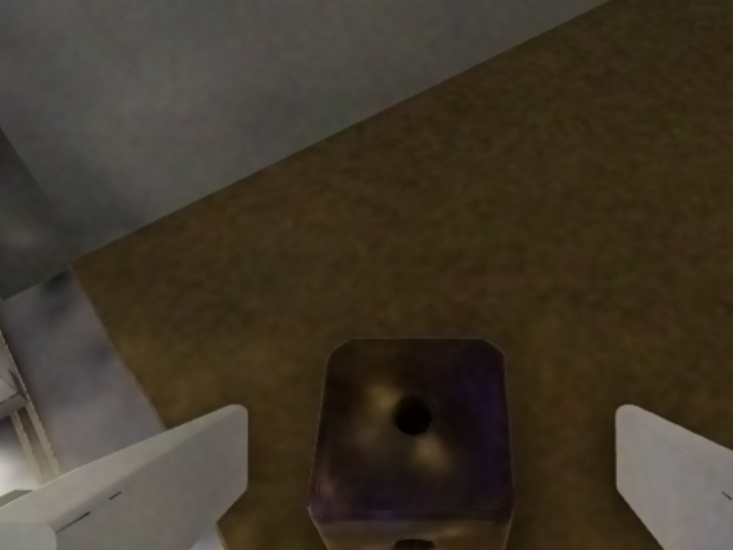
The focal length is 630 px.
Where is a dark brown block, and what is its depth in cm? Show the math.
Position in the image: (406, 477)
Endpoints: (313, 452), (512, 452)
Span in pixels = 512 − 313 = 199 px
Physical span ≈ 3.6 cm
Depth = focal length × physical span ÷ span in pixels = 630 × 3.6 ÷ 199 = 11.4 cm
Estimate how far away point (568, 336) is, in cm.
17.3
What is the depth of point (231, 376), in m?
0.165
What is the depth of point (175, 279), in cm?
18.6
